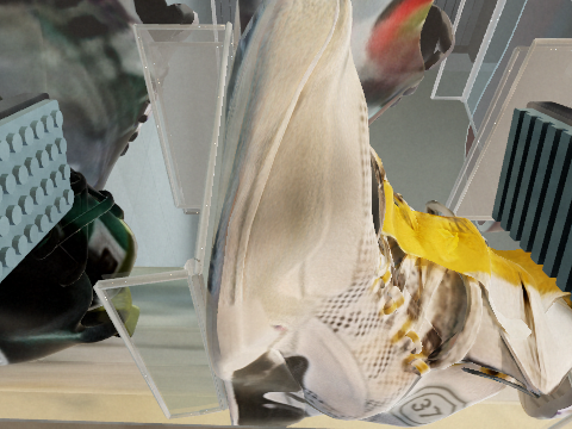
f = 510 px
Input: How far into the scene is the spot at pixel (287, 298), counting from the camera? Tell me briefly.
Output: Estimated at 5.3 in.
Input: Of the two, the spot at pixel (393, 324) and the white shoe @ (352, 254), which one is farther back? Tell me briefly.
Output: Probably the spot at pixel (393, 324).
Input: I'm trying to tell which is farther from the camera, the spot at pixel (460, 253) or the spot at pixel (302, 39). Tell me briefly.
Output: The spot at pixel (460, 253) is further.
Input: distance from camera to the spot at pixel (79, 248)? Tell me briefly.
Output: That's 8.8 in.
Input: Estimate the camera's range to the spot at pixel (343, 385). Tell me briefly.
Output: I'd estimate 7.2 in.
